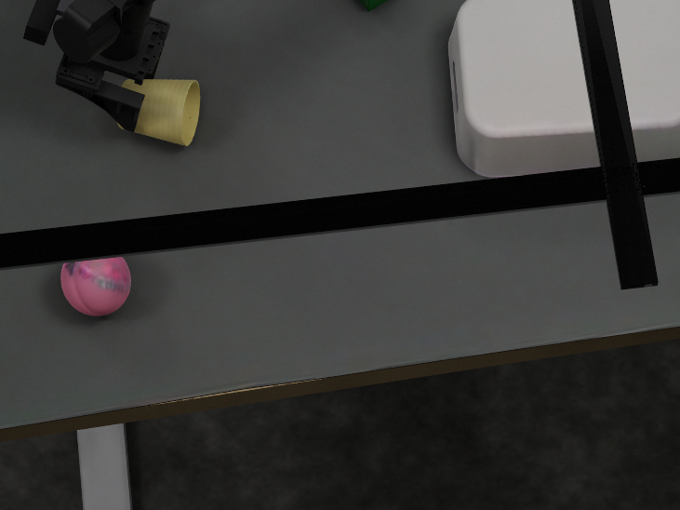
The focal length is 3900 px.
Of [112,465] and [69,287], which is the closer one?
[69,287]

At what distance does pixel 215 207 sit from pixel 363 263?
0.183 metres

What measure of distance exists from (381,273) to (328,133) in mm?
187

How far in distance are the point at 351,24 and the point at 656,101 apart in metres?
0.387

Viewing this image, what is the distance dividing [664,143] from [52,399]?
0.753 meters

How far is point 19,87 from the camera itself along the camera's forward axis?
452.6 centimetres

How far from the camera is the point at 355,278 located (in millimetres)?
4426

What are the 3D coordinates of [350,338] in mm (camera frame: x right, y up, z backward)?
(12, -94, -4395)

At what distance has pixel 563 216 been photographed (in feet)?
14.628

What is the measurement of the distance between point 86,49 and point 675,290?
0.725 meters

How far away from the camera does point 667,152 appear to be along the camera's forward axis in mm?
4454

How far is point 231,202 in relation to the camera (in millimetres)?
4466

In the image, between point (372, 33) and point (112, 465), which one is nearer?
point (372, 33)

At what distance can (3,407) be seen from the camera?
14.306 ft

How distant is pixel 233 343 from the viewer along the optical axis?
14.411 feet

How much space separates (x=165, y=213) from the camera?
4460 millimetres

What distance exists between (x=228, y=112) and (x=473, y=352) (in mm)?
411

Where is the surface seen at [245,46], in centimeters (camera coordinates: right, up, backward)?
(-11.1, 24.4, -454.9)

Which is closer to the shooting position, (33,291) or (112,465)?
(33,291)

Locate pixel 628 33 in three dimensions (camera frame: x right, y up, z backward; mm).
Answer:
(330, 253, -4452)

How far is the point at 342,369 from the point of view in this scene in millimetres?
4379
